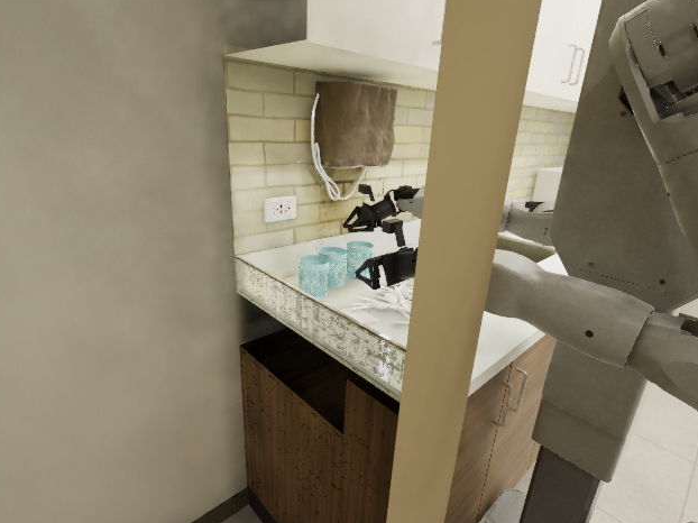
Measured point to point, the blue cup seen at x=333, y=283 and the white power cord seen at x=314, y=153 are four hundred fifteen millimetres apart.
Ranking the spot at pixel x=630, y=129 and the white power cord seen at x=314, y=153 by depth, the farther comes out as the white power cord seen at x=314, y=153.
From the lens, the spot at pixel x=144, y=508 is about one thousand one hundred sixty-eight millimetres away.
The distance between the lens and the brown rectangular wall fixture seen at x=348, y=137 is one thousand one hundred forty-five millimetres.
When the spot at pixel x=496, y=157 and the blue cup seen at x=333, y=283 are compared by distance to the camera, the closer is the spot at pixel x=496, y=157.
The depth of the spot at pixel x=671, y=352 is four hundred seventy-nine millimetres.
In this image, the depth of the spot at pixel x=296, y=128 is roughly one thousand one hundred sixty-eight millimetres.
